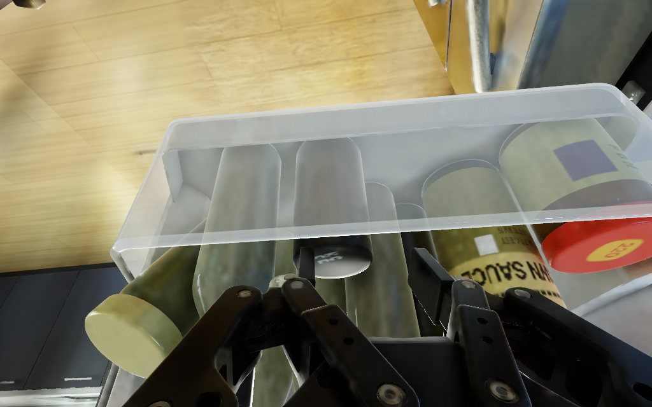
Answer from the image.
(1) Depth to the spot at x=204, y=339, please. Answer in mm. Leave out the unit.
Solution: 85
(2) Between the spot at x=399, y=264 and the spot at x=578, y=278, what's the distance? Answer in mm. Leave out the unit.
Solution: 152
(3) How far would I have to move to get from the spot at x=561, y=371 to the spot at x=421, y=291 in a straight line? Answer in mm. Leave out the unit.
Solution: 59
(4) How far is the spot at x=421, y=291 from me, looking through this camera? Answer in mm. Leave out the unit.
Solution: 149
(5) How far apart are the spot at x=204, y=339 and the spot at x=151, y=364 in real space, point to point? Answer in mm. Leave out the unit.
Solution: 105
(6) What depth would a depth sensor at the camera report for the spot at x=520, y=83? Answer in mm. Leave out the unit.
Solution: 281
